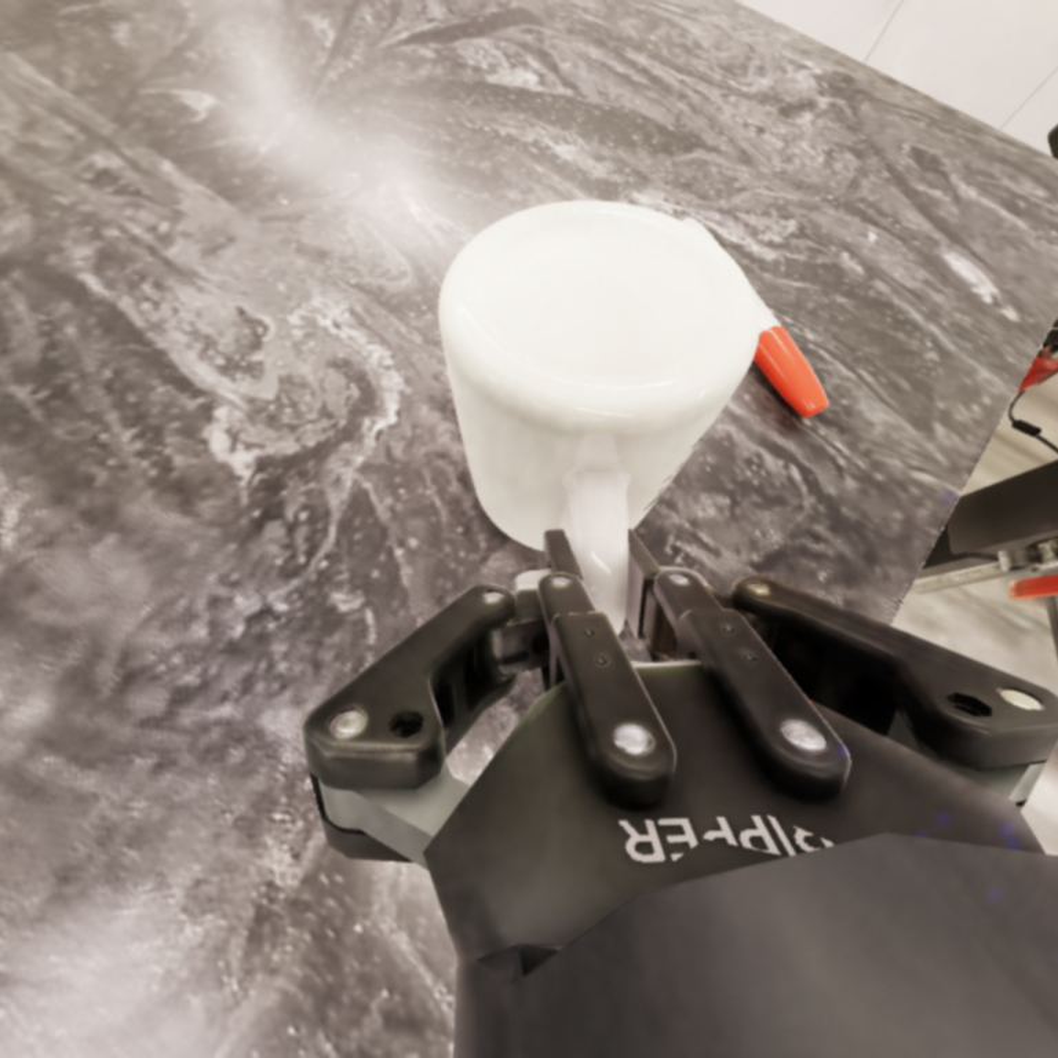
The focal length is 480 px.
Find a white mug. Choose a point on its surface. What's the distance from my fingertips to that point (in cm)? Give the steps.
Where the fingertips would meet: pixel (588, 554), depth: about 17.1 cm
White mug: pixel (536, 325), depth: about 14.0 cm
Ahead = object depth - fingertip depth = 14.0 - 17.1 = -3.1 cm
Right of the fingertips: about -2.0 cm
Down from the fingertips: about -6.8 cm
Distance = sqrt(ahead^2 + right^2 + down^2) = sqrt((-3.1)^2 + (-2.0)^2 + (-6.8)^2) = 7.7 cm
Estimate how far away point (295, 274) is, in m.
0.280
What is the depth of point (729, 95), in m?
0.328
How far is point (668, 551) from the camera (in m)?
0.239
